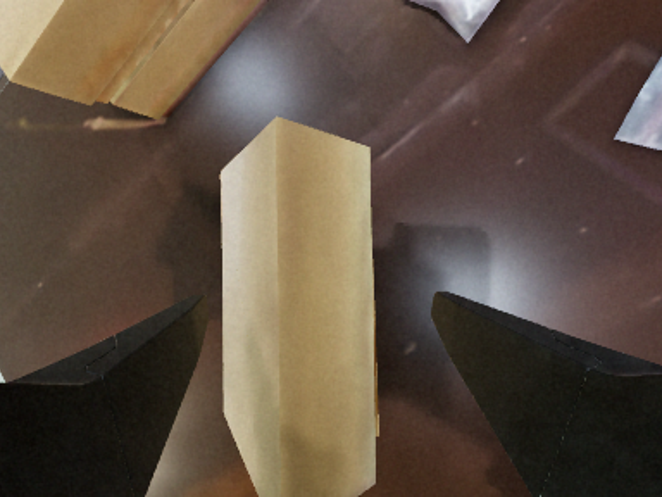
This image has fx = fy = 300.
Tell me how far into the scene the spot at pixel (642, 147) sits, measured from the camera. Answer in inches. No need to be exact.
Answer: 7
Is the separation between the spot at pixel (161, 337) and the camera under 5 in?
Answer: yes
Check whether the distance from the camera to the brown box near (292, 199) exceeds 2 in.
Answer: yes
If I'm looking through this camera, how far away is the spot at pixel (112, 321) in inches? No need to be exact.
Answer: 9
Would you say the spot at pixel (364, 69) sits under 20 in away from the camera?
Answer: yes
